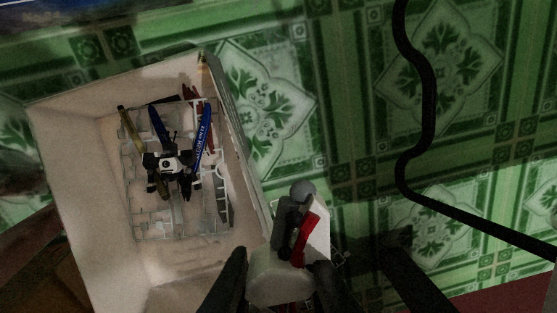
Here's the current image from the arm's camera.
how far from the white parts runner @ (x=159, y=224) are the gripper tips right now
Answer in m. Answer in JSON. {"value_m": 0.275}
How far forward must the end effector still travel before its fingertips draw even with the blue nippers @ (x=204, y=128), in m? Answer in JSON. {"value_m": 0.214}
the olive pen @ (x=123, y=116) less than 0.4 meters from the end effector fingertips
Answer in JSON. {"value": true}
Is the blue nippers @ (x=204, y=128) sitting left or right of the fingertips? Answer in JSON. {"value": "left"}
